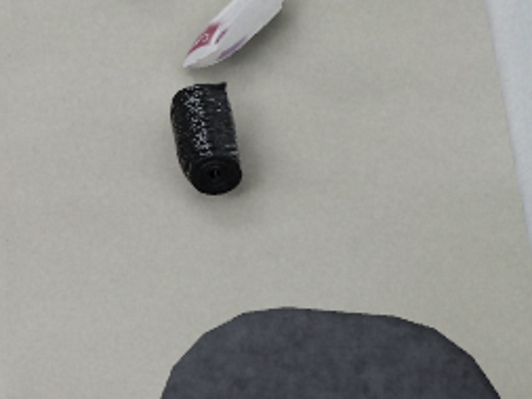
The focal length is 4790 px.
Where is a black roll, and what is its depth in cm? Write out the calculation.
Location: (198, 131)
Endpoints: (176, 145), (237, 134)
Size in pixels = √((237 − 176)² + (145 − 134)²) = 62 px
True size ≈ 5.0 cm
Distance = focal length × true size ÷ size in pixels = 4790 × 5.0 ÷ 62 = 386.3 cm
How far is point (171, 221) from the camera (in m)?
3.820
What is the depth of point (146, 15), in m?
4.122
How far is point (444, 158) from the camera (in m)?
3.909
